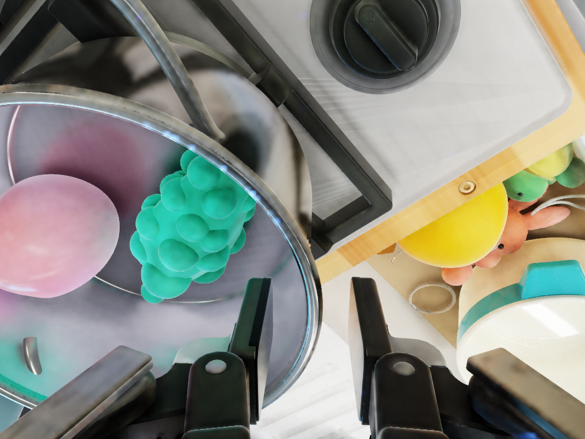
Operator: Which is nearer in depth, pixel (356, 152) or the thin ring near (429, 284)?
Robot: pixel (356, 152)
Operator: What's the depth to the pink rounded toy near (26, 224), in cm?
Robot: 15.8
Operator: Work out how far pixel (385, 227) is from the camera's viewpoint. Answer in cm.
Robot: 24.1
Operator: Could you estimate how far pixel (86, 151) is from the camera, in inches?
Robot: 7.4
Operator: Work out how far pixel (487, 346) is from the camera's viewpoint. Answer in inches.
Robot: 15.5
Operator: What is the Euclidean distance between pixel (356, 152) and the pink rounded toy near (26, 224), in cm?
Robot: 11.8
